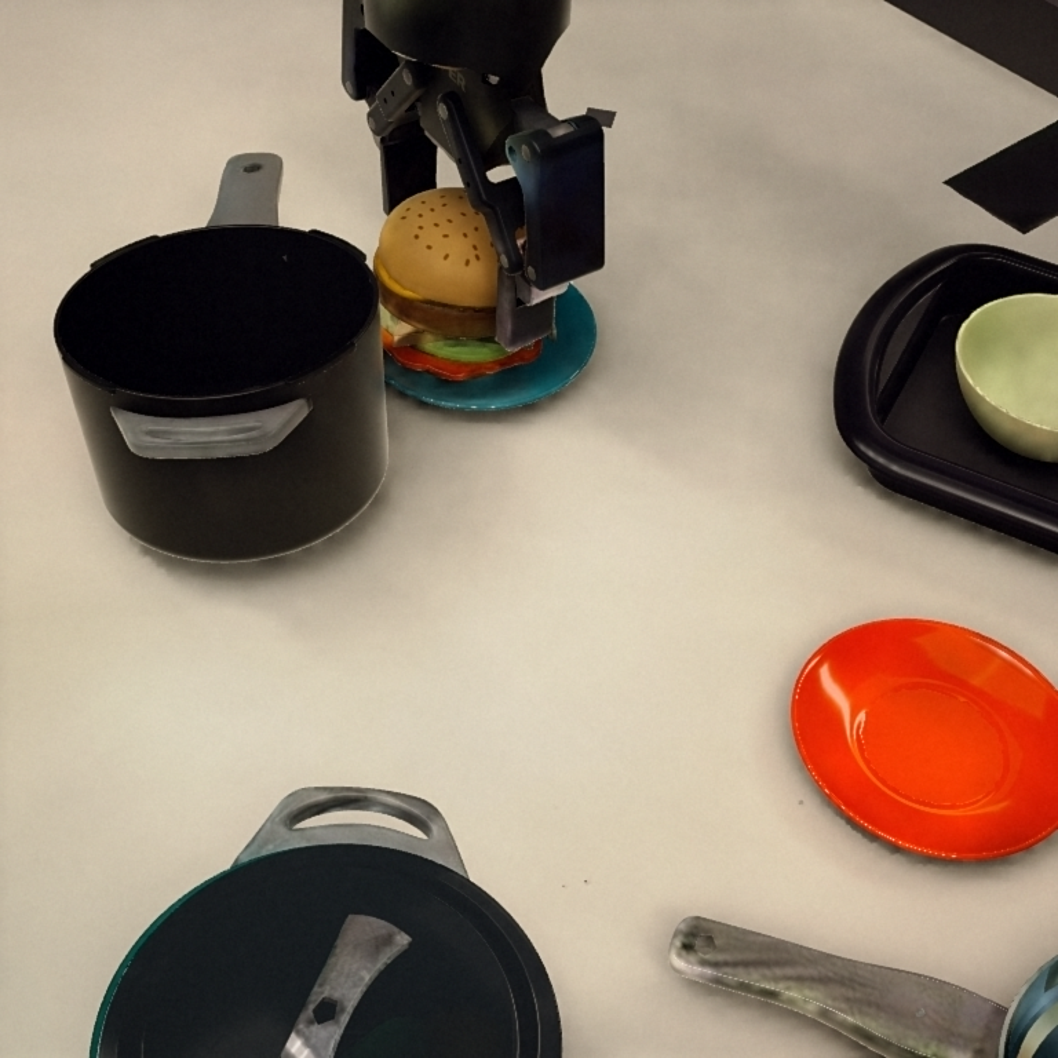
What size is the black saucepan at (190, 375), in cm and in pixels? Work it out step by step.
True size ≈ 10.8 cm
Edge pixels: (75, 410), (380, 318)
Size in the image = √((380 − 75)² + (410 − 318)²) = 319 px
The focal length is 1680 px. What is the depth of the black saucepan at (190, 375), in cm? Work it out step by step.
Distance from the camera = focal length × true size / size in the image = 1680 × 10.8 / 319 = 56.9 cm
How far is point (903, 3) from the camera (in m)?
2.400
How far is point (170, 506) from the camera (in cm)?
58.1
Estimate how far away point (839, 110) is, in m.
0.844
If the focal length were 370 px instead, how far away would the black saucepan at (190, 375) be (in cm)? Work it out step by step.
Distance from the camera = focal length × true size / size in the image = 370 × 10.8 / 319 = 12.5 cm
